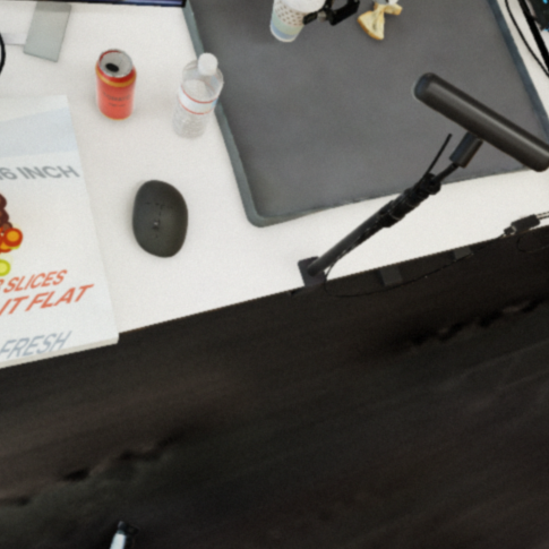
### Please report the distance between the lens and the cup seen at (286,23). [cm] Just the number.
101

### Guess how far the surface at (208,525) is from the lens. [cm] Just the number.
152

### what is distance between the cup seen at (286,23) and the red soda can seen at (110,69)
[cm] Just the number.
35

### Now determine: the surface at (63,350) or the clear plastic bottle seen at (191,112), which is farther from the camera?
clear plastic bottle seen at (191,112)

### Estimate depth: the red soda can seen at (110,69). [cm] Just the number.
87

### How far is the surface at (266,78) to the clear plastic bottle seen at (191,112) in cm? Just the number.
25

